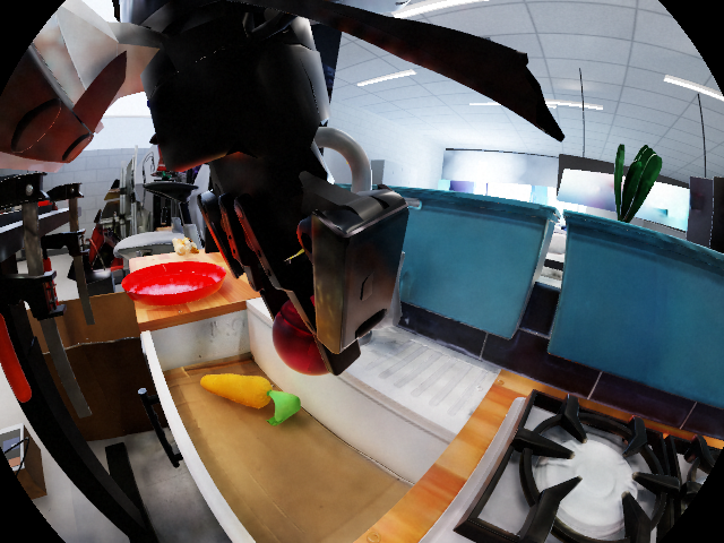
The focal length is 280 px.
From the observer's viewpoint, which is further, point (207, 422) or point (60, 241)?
point (60, 241)

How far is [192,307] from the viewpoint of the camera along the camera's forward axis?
32.9cm

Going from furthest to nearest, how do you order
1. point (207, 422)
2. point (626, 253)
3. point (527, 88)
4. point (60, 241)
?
1. point (60, 241)
2. point (207, 422)
3. point (626, 253)
4. point (527, 88)

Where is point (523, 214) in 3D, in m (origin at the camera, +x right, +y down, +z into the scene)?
(0.128, -0.045, 0.191)

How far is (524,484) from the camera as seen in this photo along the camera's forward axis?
97 millimetres

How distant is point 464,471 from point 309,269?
15.7 cm

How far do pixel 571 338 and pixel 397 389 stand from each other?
156 mm

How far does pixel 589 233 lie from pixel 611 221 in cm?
2.1

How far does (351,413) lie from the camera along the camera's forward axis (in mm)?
251

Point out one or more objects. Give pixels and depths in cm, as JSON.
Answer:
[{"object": "blue rectangular container", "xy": [662, 308], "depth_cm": 11.8}, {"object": "red plate", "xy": [160, 290], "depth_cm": 35.3}]

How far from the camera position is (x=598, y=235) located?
151 millimetres

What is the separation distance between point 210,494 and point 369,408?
0.512 feet

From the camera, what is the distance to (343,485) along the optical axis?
20.1 centimetres

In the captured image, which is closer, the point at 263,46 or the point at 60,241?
the point at 263,46

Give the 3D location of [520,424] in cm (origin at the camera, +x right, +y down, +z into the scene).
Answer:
(10.5, 10.1, 14.2)

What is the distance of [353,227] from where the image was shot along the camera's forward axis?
0.069 meters

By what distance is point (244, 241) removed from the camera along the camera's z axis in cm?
13.2

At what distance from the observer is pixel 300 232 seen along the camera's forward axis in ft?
0.262
